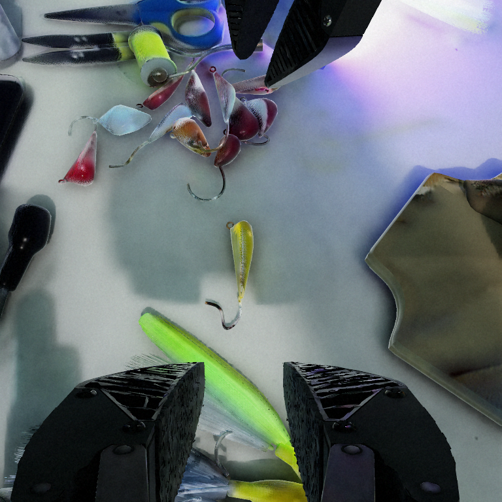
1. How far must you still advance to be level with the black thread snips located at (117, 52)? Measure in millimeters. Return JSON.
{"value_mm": 172}
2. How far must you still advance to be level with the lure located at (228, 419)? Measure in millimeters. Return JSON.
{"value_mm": 35}
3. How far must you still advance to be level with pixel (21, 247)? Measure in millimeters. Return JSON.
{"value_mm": 79}
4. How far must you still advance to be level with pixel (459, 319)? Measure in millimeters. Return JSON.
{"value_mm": 39}
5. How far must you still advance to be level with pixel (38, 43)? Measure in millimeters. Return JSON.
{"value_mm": 185}
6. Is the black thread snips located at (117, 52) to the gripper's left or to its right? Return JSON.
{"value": "left"}
